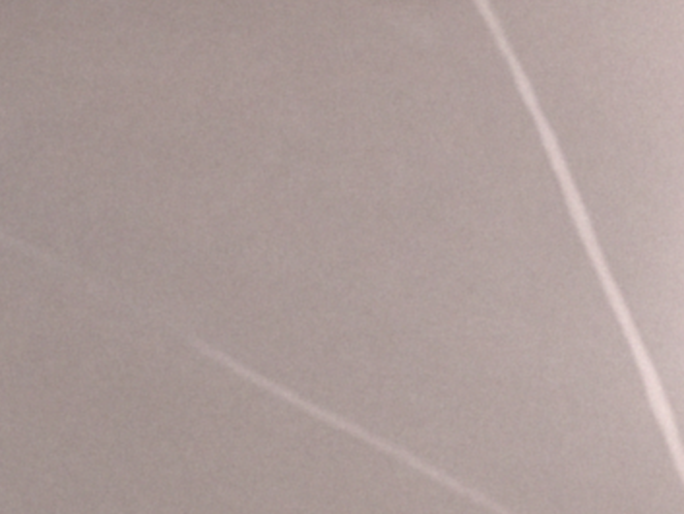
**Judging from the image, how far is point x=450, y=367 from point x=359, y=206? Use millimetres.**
72 mm

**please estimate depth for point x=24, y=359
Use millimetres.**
454 mm

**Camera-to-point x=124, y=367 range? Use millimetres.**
451 mm

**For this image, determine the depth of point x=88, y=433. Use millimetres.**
440 mm

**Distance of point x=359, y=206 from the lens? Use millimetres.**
479 mm

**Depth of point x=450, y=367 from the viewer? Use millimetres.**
447 mm

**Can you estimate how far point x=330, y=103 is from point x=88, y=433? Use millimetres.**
156 mm

